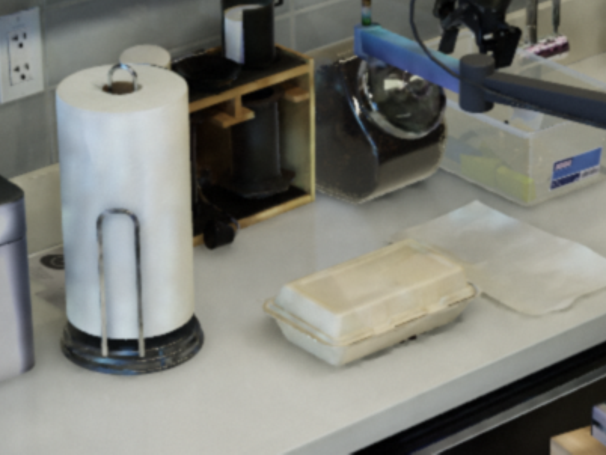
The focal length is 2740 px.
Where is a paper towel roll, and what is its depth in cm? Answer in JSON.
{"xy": [151, 152], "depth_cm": 303.1}
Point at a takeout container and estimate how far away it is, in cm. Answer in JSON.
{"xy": [400, 271], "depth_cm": 319.4}
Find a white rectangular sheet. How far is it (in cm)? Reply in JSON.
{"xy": [517, 247], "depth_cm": 340.4}
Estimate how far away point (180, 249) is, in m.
3.10
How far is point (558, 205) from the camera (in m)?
3.53
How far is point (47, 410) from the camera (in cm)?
304.9
